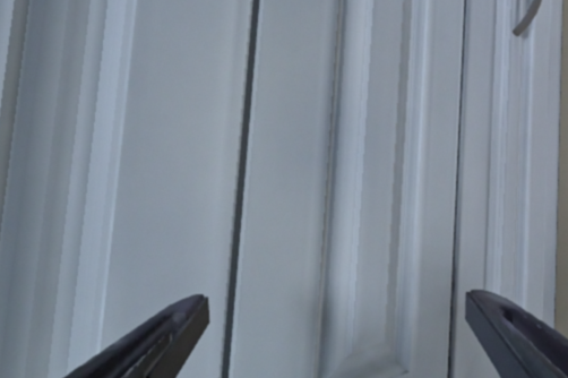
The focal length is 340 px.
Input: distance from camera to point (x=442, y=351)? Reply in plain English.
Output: The depth is 257 mm.
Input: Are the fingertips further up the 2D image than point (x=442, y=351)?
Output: Yes.
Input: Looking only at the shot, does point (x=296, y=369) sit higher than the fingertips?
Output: No.
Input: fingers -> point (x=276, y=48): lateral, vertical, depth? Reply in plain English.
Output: 30 mm to the left, 84 mm up and 86 mm forward in the gripper frame.
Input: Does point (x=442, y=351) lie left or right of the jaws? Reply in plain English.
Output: Confirmed: right.
